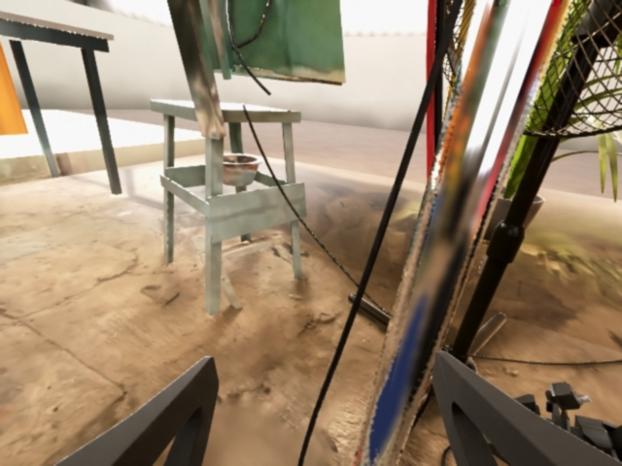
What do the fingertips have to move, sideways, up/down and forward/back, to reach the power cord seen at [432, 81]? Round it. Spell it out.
Seven centimetres to the right, ten centimetres up, fourteen centimetres forward.

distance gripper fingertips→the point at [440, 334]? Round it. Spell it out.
Ten centimetres.

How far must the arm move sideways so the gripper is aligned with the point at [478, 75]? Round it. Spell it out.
Seven centimetres to the right.

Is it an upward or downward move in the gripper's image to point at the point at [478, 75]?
Up.

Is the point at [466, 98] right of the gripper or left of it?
Right.

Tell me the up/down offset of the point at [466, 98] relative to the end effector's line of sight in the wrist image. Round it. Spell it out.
Nine centimetres up.

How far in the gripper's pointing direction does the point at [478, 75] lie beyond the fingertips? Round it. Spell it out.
Seven centimetres.

